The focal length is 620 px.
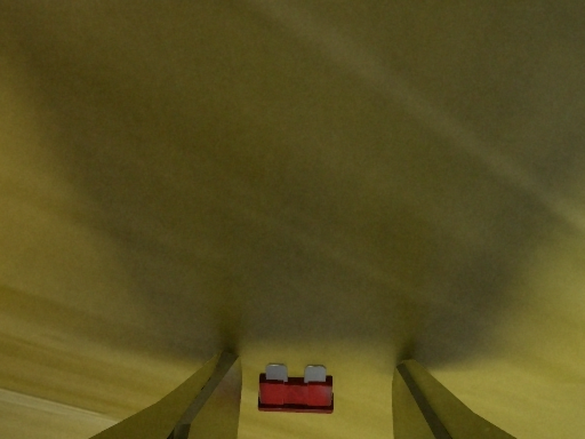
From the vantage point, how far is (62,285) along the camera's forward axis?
12.0 centimetres

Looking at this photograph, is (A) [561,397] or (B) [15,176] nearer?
(B) [15,176]

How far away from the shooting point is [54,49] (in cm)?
7.3

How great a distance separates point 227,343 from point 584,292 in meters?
0.074

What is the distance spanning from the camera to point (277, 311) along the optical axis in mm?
125

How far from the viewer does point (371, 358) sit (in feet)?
0.466

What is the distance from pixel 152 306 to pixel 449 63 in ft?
0.261

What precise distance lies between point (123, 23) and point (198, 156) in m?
0.023

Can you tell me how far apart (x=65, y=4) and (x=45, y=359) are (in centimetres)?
10.7

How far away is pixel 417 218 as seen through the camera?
0.321 feet

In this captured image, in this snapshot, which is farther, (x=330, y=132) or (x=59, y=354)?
(x=59, y=354)

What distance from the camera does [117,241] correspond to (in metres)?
0.107

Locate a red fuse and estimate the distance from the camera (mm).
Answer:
[291, 400], 156 mm

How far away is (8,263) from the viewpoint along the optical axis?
0.114m

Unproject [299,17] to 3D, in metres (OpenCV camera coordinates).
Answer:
(0.001, -0.022, 0.068)

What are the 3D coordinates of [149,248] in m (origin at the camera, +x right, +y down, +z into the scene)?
(-0.025, 0.005, 0.108)

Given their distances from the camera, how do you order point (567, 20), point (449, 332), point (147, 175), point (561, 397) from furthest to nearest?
point (561, 397) > point (449, 332) > point (147, 175) > point (567, 20)

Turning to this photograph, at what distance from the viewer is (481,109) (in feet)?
0.257
